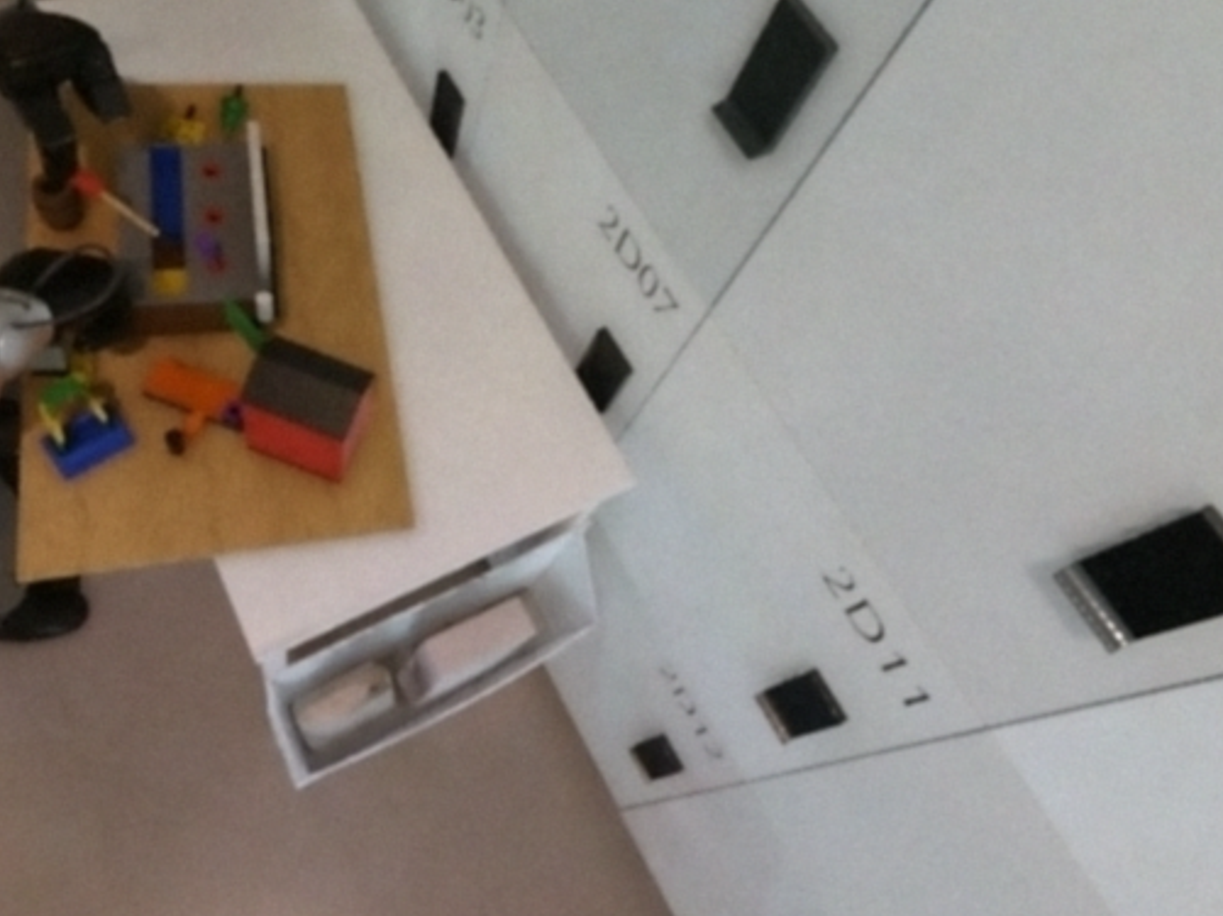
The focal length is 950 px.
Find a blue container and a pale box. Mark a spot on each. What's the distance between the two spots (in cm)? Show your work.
Blue container: at (101, 445), depth ≈ 84.2 cm
Pale box: at (428, 675), depth ≈ 98.1 cm
Offset in the image plane ≈ 37.0 cm
Depth offset = 98.1 − 84.2 = 13.9 cm
Straight-line distance = √(offset in the image plane² + depth offset²) = √(37.0² + 13.9²) = 39.5 cm
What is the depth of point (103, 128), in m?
1.01
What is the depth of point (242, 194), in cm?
93.6
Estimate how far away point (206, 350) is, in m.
0.92
